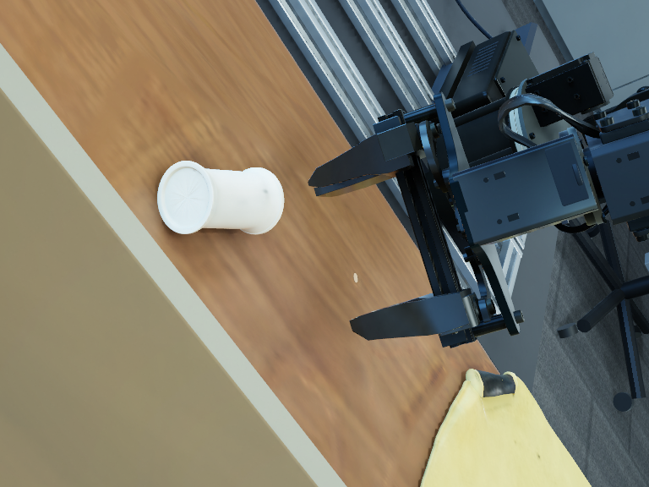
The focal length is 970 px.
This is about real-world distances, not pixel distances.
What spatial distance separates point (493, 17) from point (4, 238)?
36.89 inches

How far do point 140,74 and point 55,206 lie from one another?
28.5 cm

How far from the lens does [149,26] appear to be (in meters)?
0.439

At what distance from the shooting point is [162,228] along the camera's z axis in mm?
403

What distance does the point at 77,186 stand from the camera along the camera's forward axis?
14.4 cm

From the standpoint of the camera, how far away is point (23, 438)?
199 mm

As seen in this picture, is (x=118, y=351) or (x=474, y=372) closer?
(x=118, y=351)

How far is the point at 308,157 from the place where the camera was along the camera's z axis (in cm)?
51.6

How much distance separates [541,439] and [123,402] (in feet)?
1.662

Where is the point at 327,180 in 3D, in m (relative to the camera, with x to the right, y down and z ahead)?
(0.001, -0.026, 0.401)

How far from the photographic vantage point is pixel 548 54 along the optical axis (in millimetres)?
1029

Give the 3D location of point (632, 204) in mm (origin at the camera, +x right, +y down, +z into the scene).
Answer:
(109, -14, 346)

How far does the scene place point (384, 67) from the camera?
2.459 ft

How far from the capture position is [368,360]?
19.74 inches

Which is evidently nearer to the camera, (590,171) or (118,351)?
(118,351)

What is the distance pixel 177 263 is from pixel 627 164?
0.182 metres

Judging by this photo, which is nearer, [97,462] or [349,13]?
[97,462]
